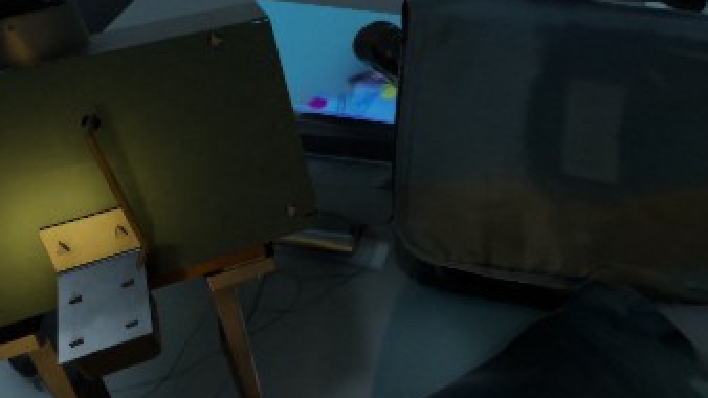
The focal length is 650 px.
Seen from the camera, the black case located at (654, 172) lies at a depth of 15.5 in.
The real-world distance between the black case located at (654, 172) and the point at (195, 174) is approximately 11.5 in.
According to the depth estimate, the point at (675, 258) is 16.3 in from the camera.
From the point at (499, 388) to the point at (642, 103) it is 7.6 in.
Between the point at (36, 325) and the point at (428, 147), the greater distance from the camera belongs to the point at (428, 147).
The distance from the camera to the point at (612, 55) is 15.2 in.
